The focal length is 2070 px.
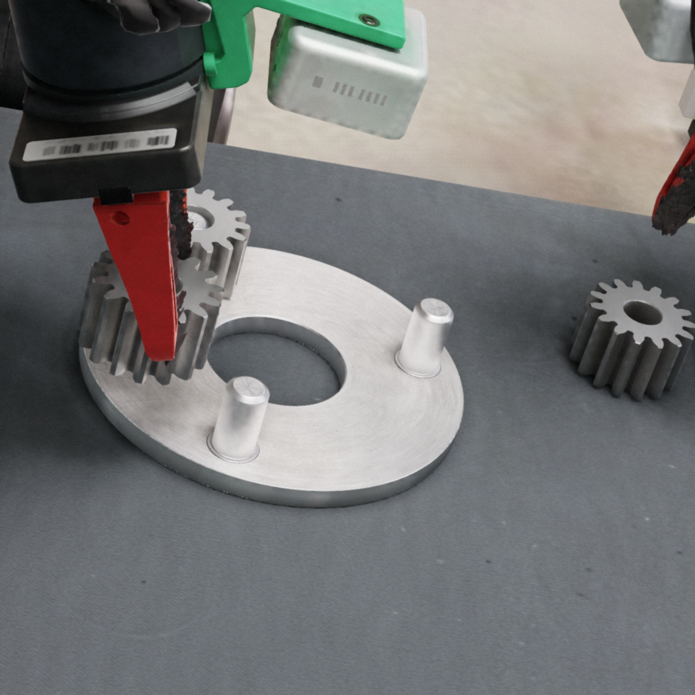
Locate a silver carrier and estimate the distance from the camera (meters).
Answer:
(209, 427), 0.692 meters

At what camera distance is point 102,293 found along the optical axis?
0.64 meters

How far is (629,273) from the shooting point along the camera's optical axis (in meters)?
0.85

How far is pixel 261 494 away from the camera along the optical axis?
0.68 meters

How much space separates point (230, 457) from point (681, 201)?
216 mm

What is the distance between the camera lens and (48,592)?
2.048 feet

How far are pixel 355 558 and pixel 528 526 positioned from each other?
68 millimetres

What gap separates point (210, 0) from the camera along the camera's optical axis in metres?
0.58

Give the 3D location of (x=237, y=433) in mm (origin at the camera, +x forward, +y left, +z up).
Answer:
(675, 36, -28)

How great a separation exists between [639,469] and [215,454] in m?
0.16

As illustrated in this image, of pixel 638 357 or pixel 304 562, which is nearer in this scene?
pixel 304 562

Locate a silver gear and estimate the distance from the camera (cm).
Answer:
(627, 354), 76.7 cm

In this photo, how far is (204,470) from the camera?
677mm

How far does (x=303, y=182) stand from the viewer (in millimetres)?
846

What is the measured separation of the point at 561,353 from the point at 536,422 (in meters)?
0.05

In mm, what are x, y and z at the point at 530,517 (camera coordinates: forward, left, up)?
(708, -62, -58)

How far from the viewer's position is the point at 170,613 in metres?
0.63

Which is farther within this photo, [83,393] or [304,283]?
[304,283]

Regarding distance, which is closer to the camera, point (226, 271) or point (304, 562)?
point (304, 562)
